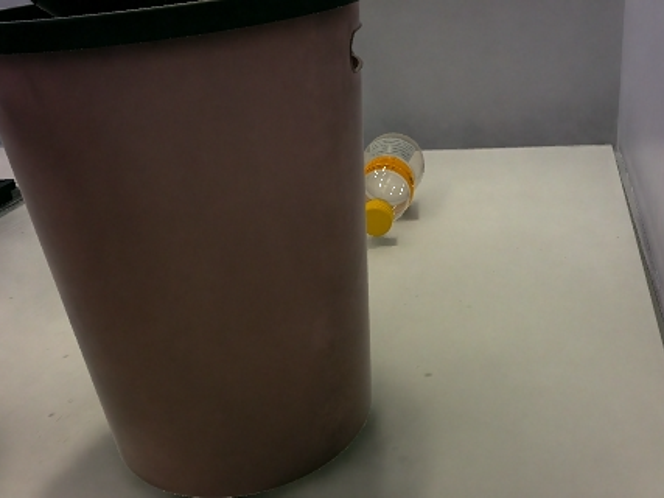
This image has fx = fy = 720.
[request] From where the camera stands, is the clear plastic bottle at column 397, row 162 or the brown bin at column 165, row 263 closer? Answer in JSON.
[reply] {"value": "brown bin"}
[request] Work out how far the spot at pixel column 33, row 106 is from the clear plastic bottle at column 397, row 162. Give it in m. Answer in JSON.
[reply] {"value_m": 0.457}
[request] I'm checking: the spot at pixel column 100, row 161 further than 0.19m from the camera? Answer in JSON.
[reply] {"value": true}
